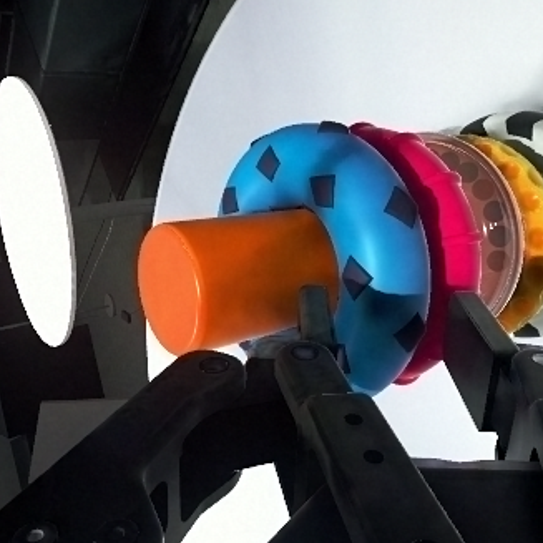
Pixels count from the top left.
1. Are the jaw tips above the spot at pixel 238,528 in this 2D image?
Yes
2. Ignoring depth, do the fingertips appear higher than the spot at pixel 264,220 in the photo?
No
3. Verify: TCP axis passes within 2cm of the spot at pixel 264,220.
No
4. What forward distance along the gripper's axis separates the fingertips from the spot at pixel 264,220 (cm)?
Roughly 2.8cm
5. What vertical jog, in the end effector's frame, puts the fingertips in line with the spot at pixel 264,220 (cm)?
Up by 2.0cm
